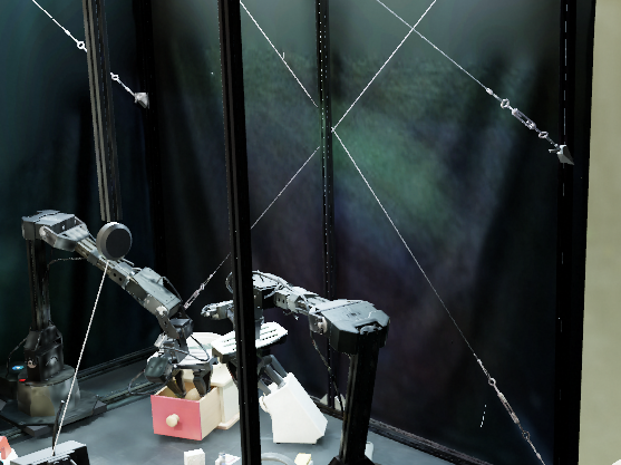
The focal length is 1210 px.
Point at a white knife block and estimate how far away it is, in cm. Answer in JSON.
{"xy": [300, 410], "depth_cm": 251.0}
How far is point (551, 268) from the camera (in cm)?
218.2
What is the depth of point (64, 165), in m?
2.761
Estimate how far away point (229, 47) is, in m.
1.484
